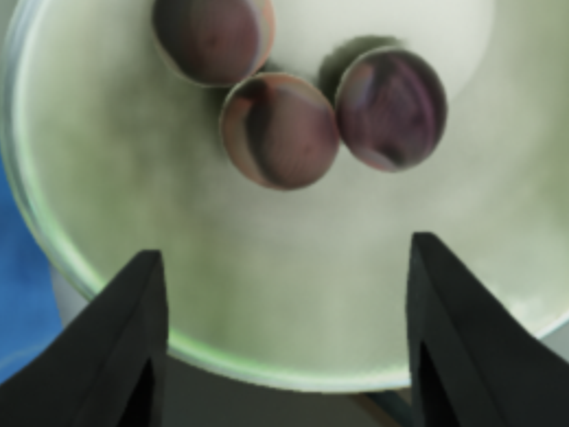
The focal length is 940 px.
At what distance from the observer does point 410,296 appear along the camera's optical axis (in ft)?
0.421

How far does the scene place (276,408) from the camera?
0.658 meters

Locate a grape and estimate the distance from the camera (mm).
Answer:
(381, 114), 194 mm

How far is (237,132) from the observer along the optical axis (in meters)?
0.200

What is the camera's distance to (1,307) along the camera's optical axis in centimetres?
25.4

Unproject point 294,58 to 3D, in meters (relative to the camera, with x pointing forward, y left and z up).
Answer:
(0.213, -0.002, 0.035)

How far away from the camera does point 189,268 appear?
0.203m

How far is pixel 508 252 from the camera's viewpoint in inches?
7.81

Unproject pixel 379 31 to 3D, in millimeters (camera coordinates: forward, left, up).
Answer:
(208, -21, 40)

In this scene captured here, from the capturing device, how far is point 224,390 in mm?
619

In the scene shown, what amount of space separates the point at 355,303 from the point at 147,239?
0.156ft

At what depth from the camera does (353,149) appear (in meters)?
0.203
